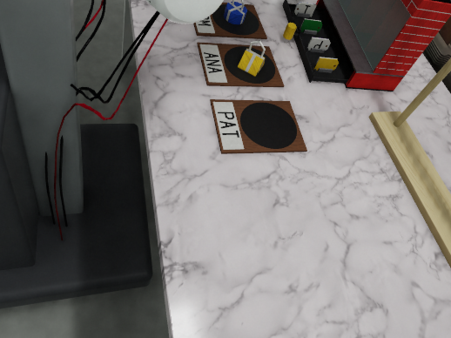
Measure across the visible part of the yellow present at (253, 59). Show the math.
Physical size ≈ 6.5 cm
Edge pixels: (247, 72), (261, 42)
Apparent size = √((261 - 247)² + (72 - 42)²) = 33 px
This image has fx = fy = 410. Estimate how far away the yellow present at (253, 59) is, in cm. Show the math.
Depth = focal length × physical size / apparent size = 410 × 6.5 / 33 = 80.8 cm
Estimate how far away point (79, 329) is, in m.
1.107
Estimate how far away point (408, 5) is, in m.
0.754
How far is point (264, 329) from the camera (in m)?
0.522
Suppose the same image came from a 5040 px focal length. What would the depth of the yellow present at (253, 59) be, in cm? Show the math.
Depth = focal length × physical size / apparent size = 5040 × 6.5 / 33 = 992.7 cm
